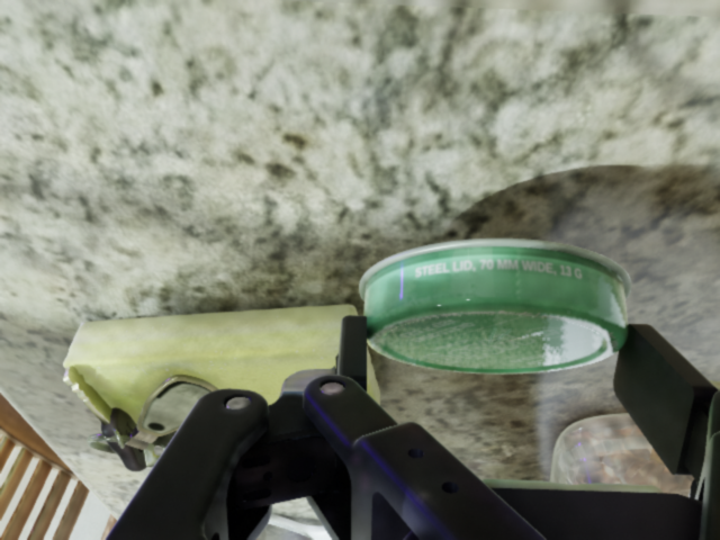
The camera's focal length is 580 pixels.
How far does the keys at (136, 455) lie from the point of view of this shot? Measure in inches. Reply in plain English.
It's 9.6 inches away.
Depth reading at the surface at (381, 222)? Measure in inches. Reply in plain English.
About 7.3 inches.
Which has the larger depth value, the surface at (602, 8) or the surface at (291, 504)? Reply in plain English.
Farther: the surface at (291, 504)
